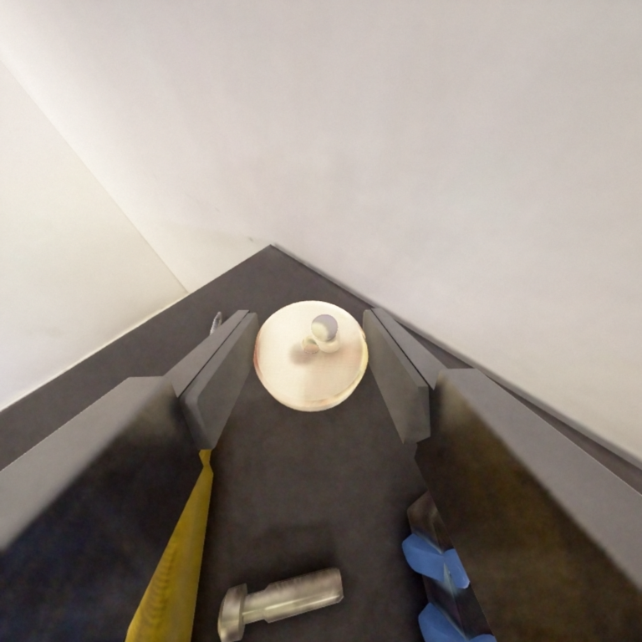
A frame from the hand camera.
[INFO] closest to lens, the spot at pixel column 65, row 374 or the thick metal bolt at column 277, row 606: thick metal bolt at column 277, row 606
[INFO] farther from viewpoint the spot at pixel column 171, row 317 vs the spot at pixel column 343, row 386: spot at pixel column 171, row 317
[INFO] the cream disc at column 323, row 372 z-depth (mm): 65
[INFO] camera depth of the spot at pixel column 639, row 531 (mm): 16
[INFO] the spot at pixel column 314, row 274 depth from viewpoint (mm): 155
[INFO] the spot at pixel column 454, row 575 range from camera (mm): 60
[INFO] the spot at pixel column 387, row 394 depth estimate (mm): 52
